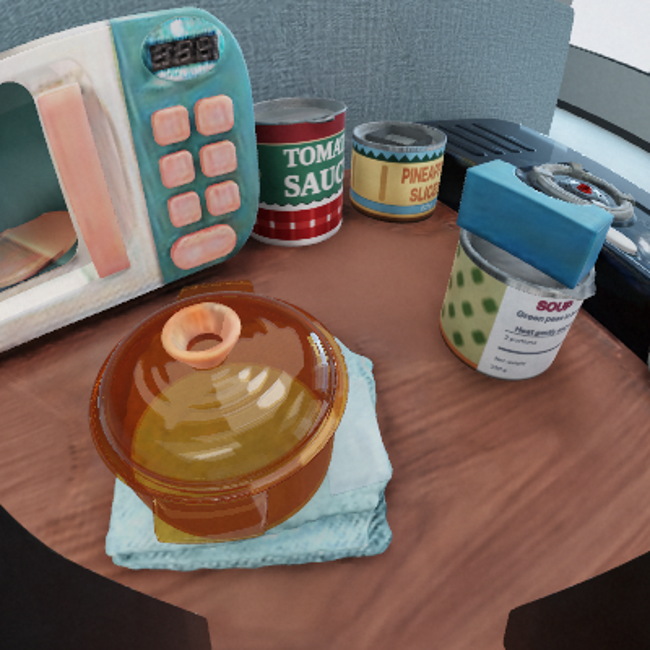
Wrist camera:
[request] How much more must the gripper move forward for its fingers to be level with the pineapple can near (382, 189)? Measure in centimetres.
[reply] 20.1 centimetres
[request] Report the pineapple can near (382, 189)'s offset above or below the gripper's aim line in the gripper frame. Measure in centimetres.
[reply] 17.3 centimetres up
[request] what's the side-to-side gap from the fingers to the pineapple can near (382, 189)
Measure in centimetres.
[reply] 2.9 centimetres right
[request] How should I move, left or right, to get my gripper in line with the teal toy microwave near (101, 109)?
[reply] left
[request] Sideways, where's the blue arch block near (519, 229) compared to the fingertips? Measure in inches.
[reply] 2.8 inches right
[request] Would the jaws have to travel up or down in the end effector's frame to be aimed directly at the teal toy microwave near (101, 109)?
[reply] up
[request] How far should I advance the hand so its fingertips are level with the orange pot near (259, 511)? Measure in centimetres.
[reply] 2.2 centimetres
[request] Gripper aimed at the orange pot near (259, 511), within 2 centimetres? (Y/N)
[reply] N
